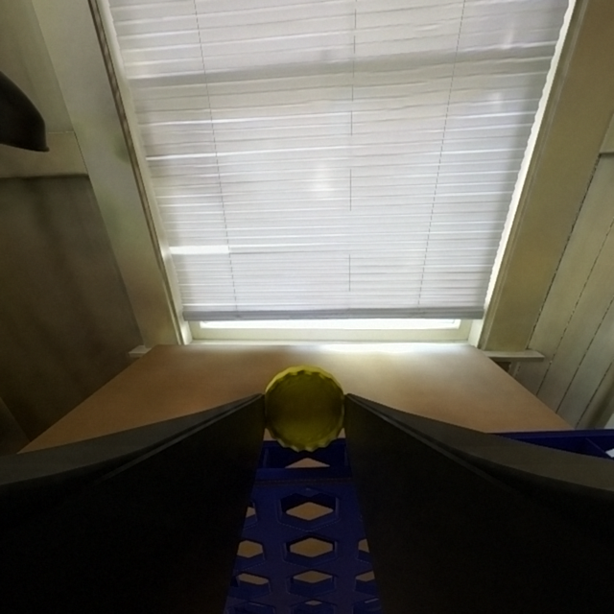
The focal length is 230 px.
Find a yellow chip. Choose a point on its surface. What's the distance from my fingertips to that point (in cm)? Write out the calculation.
Where the fingertips would meet: pixel (301, 404), depth ≈ 8.7 cm
Yellow chip: pixel (296, 397), depth ≈ 8.5 cm
Ahead = object depth − fingertip depth = 8.5 − 8.7 = -0.2 cm
Right of the fingertips ≈ -0.2 cm
Down from the fingertips ≈ -0.3 cm
Total distance = √(ahead² + right² + down²) = √((-0.2)² + (-0.2)² + (-0.3)²) = 0.4 cm
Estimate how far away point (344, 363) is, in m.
0.56
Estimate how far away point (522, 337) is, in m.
0.64
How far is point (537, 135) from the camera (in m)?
0.48
